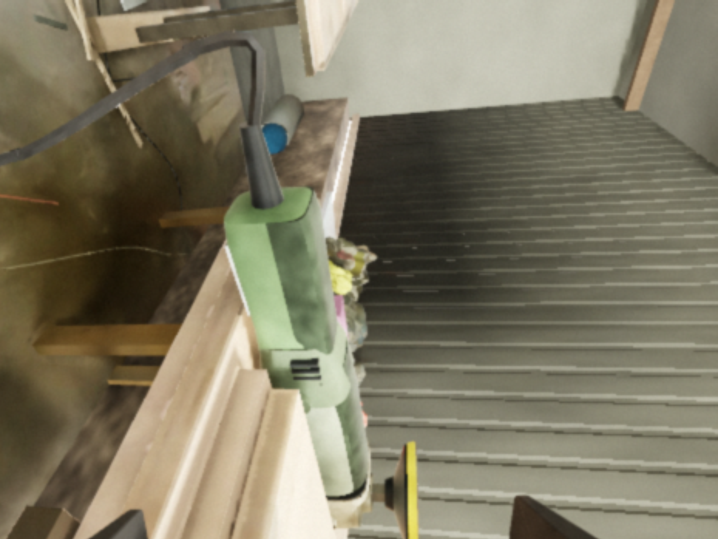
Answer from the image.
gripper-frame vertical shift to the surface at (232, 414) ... down by 2 inches
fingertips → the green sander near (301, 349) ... 6 inches
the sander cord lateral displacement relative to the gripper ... left by 3 inches
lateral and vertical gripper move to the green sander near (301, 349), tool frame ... left by 1 inch, down by 1 inch
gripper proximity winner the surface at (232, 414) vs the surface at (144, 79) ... the surface at (232, 414)
